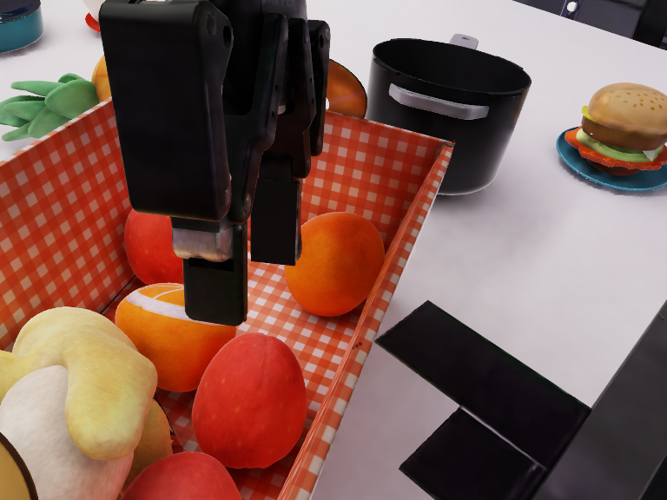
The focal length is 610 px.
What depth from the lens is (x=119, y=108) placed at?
0.161 meters

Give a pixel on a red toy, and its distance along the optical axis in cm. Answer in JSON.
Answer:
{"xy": [230, 426], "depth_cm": 24.1}

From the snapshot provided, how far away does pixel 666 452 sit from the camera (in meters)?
1.214

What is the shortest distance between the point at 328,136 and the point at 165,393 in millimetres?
160

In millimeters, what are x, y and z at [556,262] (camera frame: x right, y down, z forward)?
(150, 8, 408)

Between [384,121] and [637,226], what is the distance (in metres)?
0.206

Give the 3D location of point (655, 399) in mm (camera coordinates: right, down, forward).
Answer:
(697, 325, 1317)

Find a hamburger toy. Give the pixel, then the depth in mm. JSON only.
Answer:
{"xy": [629, 134], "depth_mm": 467}

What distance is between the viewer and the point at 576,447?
120.3 centimetres

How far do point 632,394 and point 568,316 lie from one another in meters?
1.114

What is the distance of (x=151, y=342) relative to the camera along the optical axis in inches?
10.36

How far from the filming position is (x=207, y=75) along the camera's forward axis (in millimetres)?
154

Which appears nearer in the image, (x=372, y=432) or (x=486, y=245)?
(x=372, y=432)

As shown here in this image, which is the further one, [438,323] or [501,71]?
[501,71]

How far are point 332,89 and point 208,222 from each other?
15.6 centimetres

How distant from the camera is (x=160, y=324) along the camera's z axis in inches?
10.34

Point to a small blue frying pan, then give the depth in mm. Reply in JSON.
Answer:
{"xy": [12, 30], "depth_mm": 565}

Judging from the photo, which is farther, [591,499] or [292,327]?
[591,499]

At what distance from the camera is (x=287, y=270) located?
1.077ft

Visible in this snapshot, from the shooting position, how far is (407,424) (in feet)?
0.977
